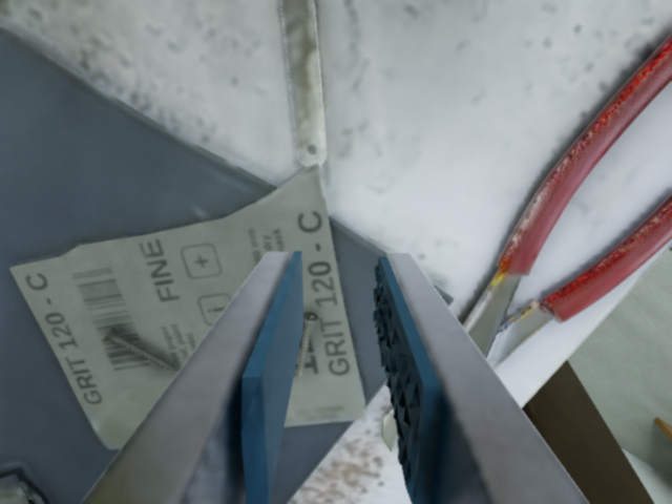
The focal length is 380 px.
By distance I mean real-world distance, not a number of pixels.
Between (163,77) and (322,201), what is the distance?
0.080 metres

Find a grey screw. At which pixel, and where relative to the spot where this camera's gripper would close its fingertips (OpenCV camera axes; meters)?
[307,334], offset (-0.014, 0.029, 0.083)

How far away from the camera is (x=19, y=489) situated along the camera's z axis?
0.214 m

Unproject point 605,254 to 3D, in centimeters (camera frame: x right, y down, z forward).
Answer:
(12.2, 0.1, 17.3)

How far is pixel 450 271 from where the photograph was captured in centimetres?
17.8

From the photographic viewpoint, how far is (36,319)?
188 mm

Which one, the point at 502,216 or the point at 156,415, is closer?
the point at 156,415

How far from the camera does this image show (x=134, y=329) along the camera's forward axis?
0.187 metres

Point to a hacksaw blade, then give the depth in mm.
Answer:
[305, 68], 148 mm

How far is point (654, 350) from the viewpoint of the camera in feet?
4.371

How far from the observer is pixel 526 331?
18.2 cm

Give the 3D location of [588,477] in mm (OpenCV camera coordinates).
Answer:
(495, 441, 748)

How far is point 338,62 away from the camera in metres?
0.149

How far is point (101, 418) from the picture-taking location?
8.11 inches

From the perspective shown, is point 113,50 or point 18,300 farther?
point 18,300

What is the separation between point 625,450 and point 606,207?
1.835m

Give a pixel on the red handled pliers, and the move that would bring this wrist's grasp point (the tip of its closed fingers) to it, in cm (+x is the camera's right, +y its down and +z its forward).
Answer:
[592,151], offset (9.9, -4.8, 5.1)

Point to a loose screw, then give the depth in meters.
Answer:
(123, 341), 0.183 meters

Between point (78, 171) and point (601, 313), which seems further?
point (601, 313)

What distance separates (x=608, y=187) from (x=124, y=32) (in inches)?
8.14
